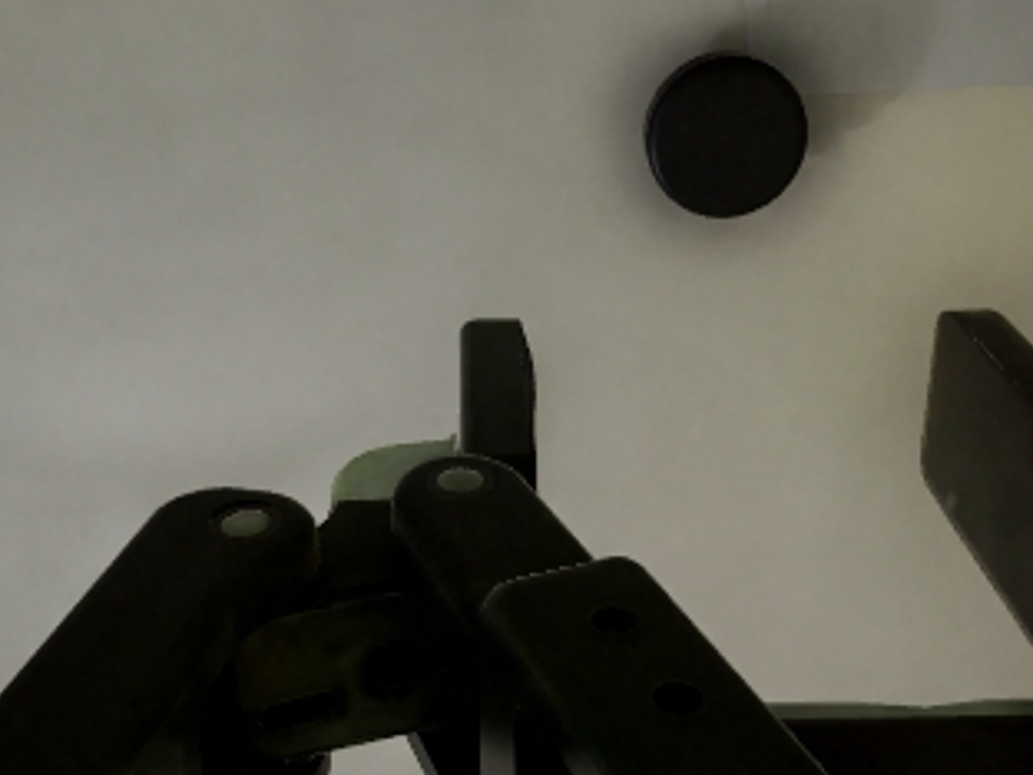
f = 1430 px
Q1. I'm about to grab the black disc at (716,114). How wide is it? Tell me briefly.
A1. I'd say 2.1 cm.

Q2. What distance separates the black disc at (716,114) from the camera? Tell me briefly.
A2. 18.7 cm or so.

